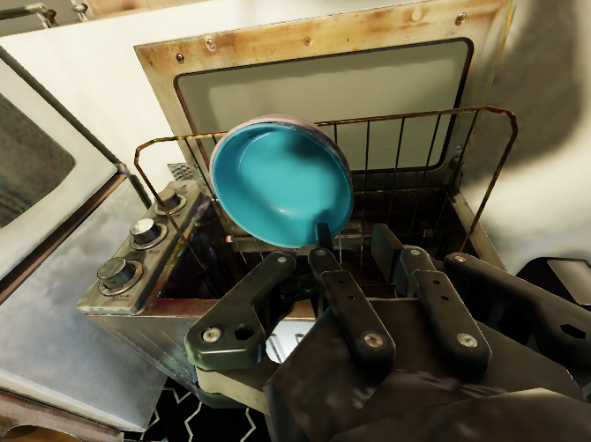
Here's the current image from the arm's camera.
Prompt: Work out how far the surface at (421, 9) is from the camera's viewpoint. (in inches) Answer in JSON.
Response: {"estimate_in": 8.8}

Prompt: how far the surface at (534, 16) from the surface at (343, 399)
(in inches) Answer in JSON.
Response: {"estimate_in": 16.0}

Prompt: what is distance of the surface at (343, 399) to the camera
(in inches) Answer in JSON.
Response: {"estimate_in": 2.5}

